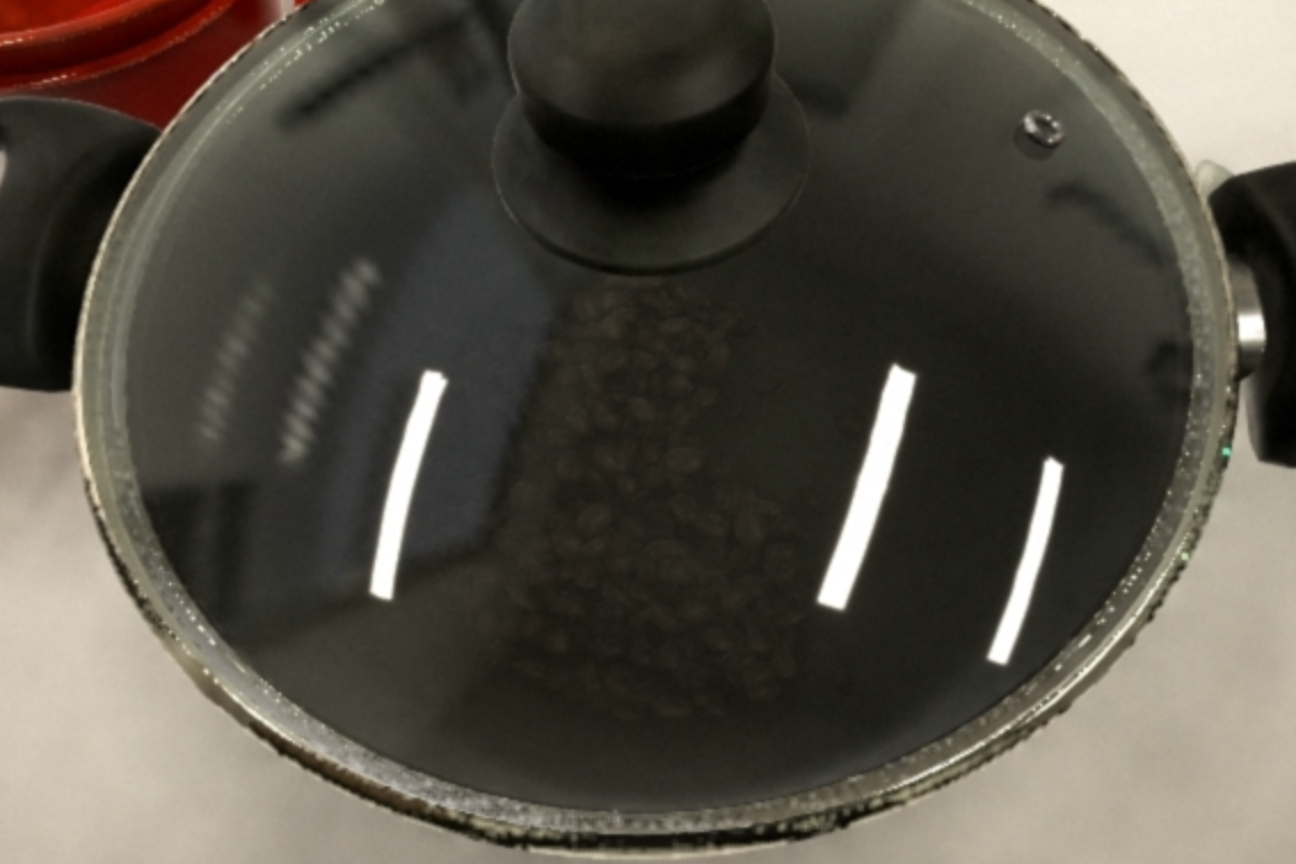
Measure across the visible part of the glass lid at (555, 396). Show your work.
Physical span ≈ 22.6 cm
Opposite edges: (73, 396), (1238, 396)
Span in pixels = 1238 - 73 = 1165 px
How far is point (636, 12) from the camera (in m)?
0.109
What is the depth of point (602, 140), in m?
0.109
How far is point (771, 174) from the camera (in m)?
0.128
